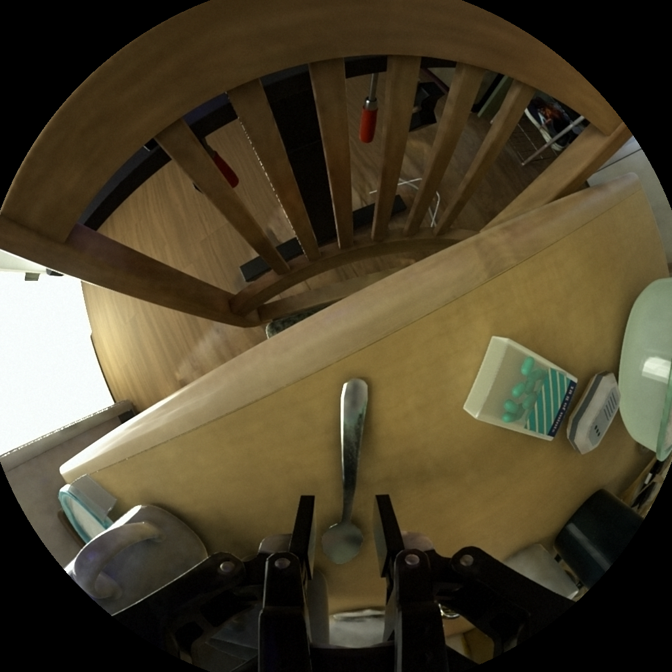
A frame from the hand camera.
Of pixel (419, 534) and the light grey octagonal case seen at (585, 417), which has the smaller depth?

Pixel (419, 534).

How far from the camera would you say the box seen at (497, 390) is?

About 10.0 centimetres.

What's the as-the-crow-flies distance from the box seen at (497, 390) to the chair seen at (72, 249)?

About 26.1 centimetres.

